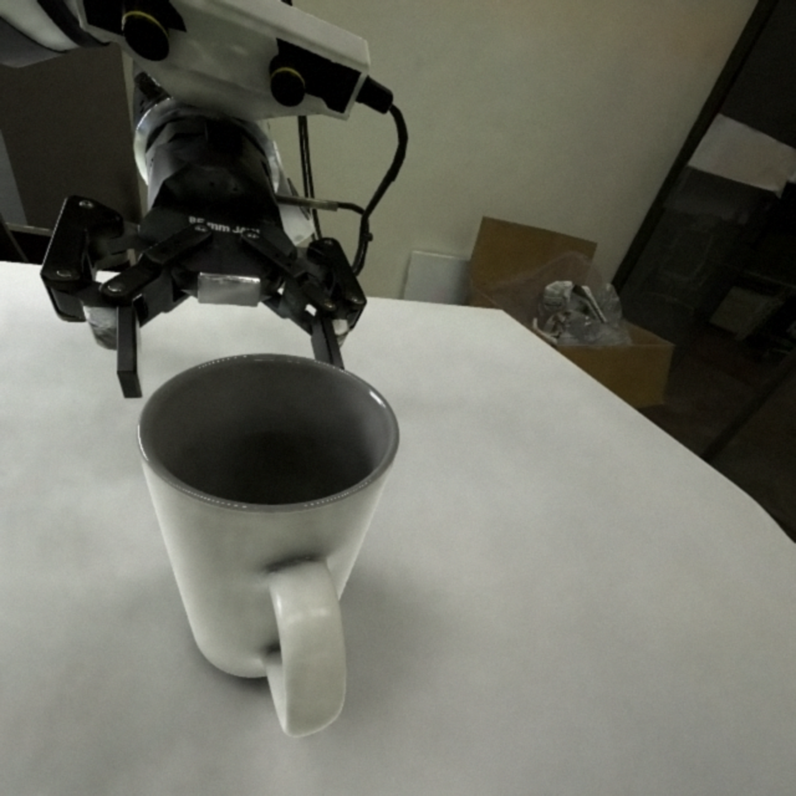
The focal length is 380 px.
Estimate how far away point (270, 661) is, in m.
0.143
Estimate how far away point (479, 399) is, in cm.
43.2
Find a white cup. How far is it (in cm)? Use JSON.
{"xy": [253, 434], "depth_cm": 17.6}
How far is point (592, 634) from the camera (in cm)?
22.8
